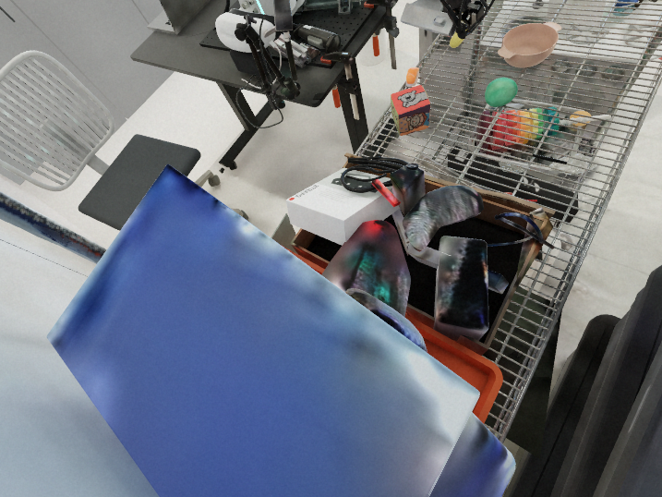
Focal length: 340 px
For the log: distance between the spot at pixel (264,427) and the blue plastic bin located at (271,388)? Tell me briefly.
I get 23 millimetres.

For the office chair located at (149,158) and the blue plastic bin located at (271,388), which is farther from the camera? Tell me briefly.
The office chair lies farther out.

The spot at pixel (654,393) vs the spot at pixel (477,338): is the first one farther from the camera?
Yes

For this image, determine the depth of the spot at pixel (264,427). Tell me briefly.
218 millimetres from the camera.

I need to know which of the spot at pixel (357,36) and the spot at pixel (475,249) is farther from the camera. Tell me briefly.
The farther one is the spot at pixel (357,36).

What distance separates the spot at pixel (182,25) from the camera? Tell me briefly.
The camera is 1341 millimetres from the spot at pixel (182,25).

